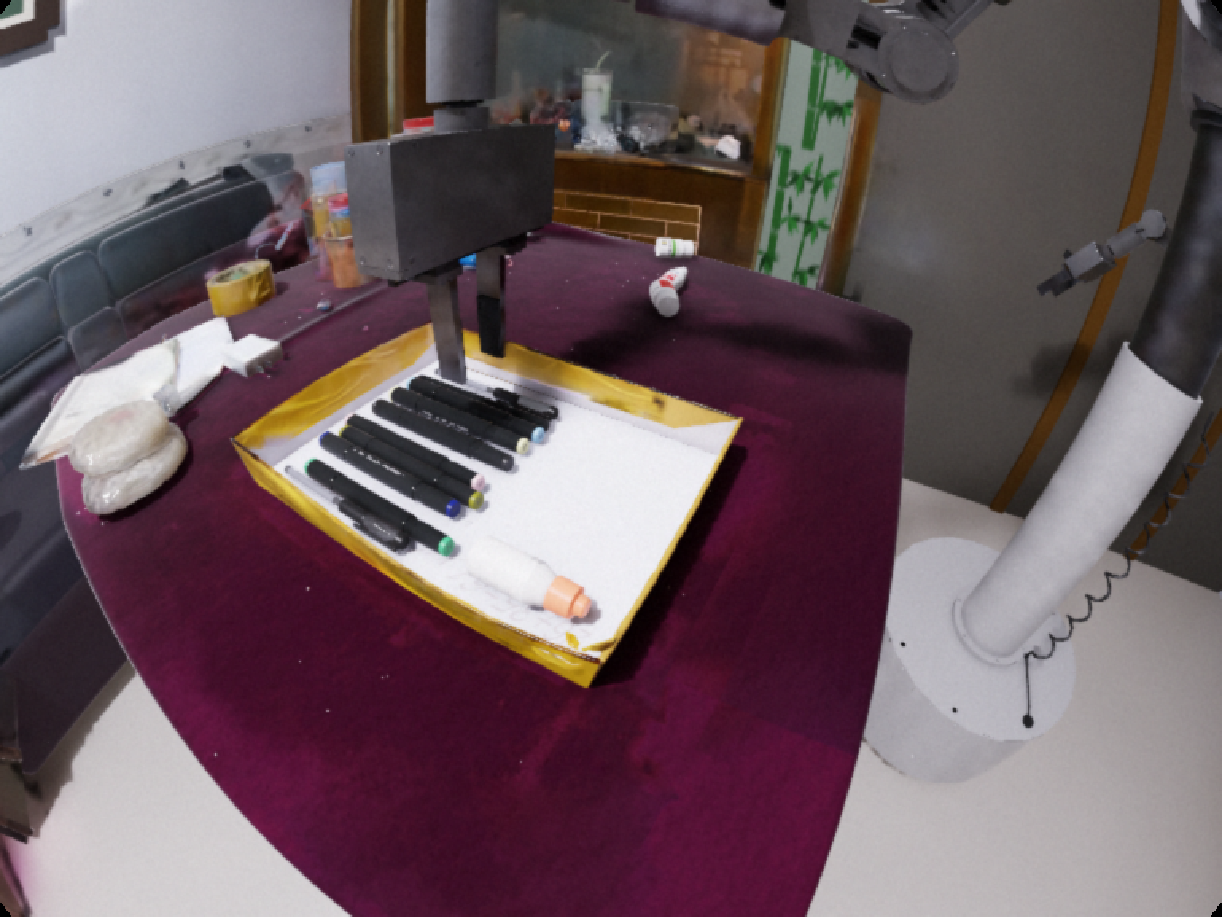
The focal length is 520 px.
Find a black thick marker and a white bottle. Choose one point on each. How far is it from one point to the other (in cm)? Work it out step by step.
Black thick marker: pixel (393, 416), depth: about 40.9 cm
White bottle: pixel (486, 558), depth: about 28.5 cm
Difference across the image: about 14.4 cm
Depth difference = 40.9 - 28.5 = 12.4 cm
Total distance = sqrt(difference across the image^2 + depth difference^2) = sqrt(14.4^2 + 12.4^2) = 19.0 cm
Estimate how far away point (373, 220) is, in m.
0.26
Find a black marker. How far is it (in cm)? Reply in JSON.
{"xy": [374, 502], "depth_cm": 32.7}
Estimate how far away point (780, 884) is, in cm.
17.4
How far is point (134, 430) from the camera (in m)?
0.32
